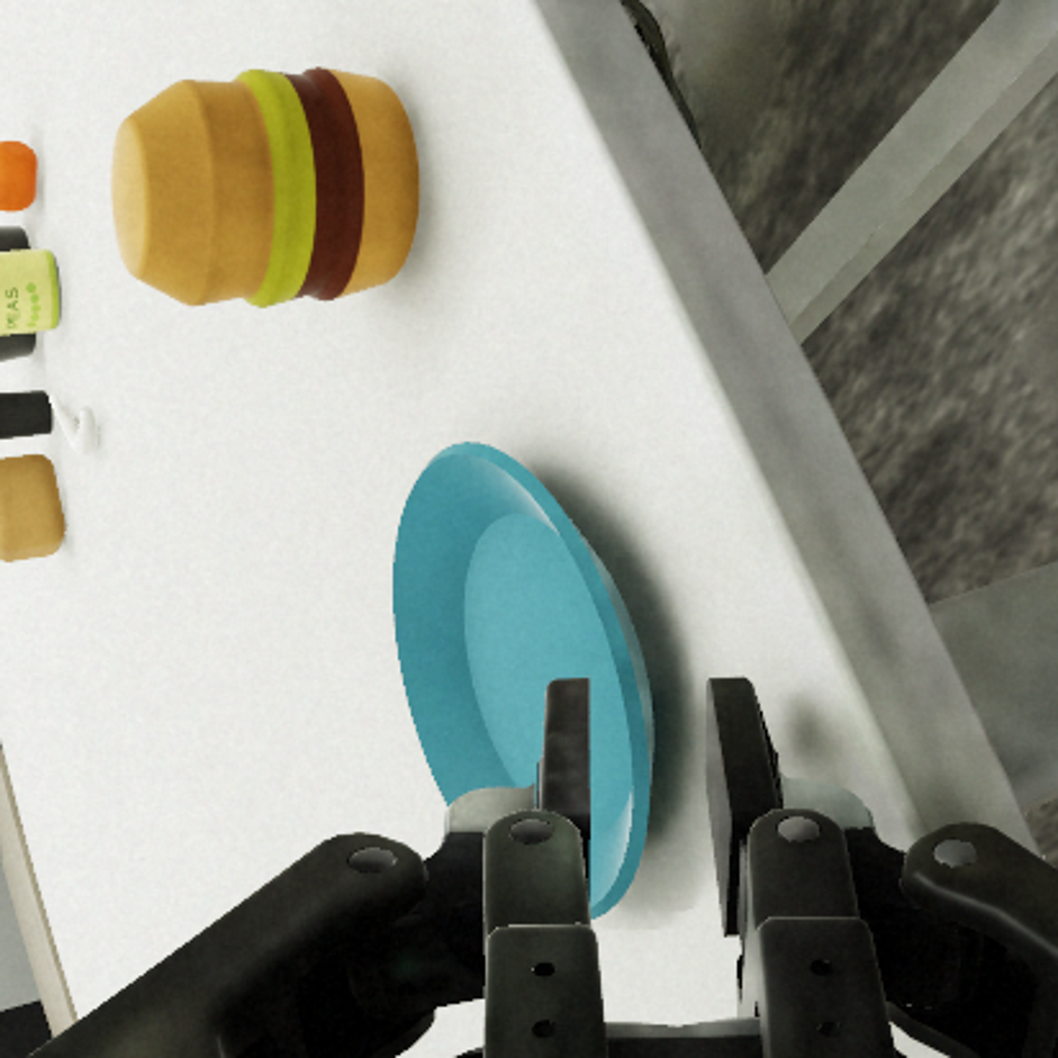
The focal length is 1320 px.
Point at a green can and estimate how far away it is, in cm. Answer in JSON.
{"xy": [16, 281], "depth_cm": 66.1}
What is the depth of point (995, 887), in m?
0.14
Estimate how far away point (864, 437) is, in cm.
131.9
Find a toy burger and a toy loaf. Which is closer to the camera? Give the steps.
Toy burger: at (291, 191), depth ≈ 26.2 cm
Toy loaf: at (37, 532), depth ≈ 73.7 cm
Compare the depths: 26.2 < 73.7
Closer to the camera: toy burger
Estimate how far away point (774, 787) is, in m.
0.17
